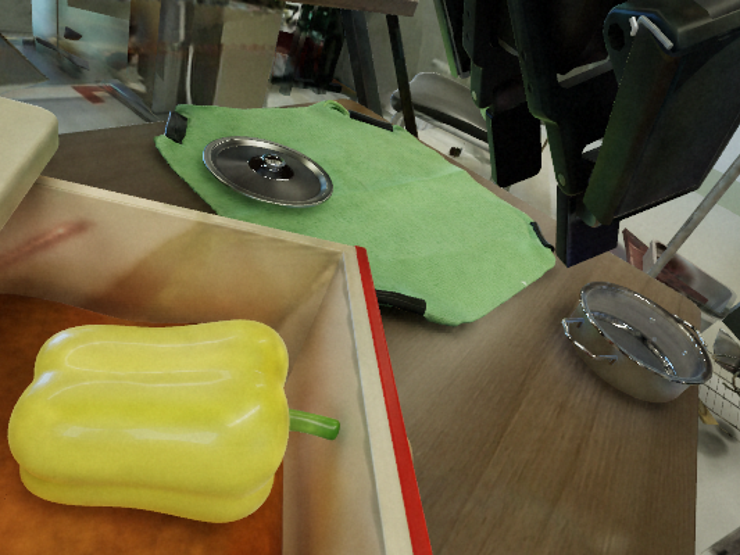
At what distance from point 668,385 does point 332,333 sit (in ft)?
0.847

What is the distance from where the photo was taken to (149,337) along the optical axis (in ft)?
0.395

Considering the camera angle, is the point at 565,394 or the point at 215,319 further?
the point at 565,394

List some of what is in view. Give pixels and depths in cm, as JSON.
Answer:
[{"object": "yellow pepper", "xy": [68, 433], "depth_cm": 10.3}, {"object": "silver pot lid", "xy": [272, 163], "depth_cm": 37.9}]

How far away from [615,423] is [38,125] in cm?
31.9

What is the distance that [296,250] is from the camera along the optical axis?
17.2 cm

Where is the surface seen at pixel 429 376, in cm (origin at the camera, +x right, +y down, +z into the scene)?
(3.4, 5.6, 28.4)

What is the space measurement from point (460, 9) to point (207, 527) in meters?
0.197

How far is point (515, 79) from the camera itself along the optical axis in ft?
0.645

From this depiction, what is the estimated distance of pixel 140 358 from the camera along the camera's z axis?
0.116m

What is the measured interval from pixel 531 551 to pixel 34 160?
23.4 centimetres

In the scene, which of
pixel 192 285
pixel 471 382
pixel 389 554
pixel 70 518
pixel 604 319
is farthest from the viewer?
pixel 604 319

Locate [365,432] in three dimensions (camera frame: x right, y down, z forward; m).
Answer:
(-0.001, 0.037, 0.122)

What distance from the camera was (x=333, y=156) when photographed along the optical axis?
0.458 meters

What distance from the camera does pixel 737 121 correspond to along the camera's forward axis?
11.8 centimetres

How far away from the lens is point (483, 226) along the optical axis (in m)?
0.452

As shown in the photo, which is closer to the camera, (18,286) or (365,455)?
(365,455)

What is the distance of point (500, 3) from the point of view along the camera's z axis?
155 millimetres
